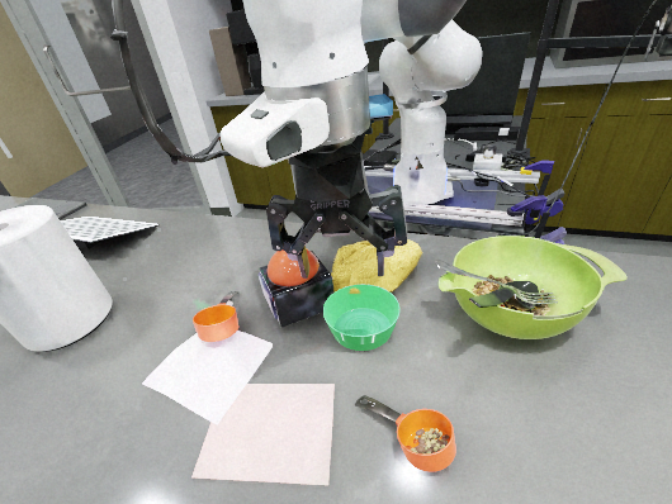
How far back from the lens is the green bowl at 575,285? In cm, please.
55

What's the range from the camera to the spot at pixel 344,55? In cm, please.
27

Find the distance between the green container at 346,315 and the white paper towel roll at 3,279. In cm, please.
54

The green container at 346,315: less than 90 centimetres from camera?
yes

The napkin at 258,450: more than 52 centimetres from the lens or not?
no

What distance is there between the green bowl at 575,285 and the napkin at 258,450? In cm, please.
51

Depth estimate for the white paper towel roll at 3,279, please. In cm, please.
50

